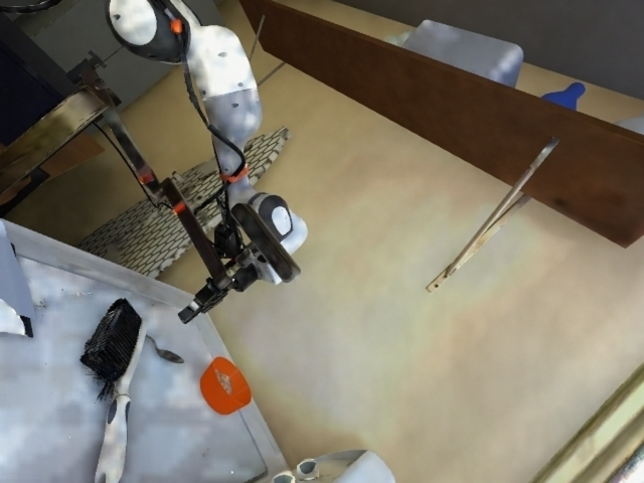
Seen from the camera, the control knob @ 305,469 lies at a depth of 50.9 cm.
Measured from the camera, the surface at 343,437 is 71.5 cm away.
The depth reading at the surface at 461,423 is 65.7 cm.
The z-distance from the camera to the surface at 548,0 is 84.5 cm.
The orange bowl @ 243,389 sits 67.6 cm from the camera.
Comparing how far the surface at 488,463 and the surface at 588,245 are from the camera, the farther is the surface at 588,245.
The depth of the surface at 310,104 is 128.1 cm.
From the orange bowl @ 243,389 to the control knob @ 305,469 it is 23.1 cm.
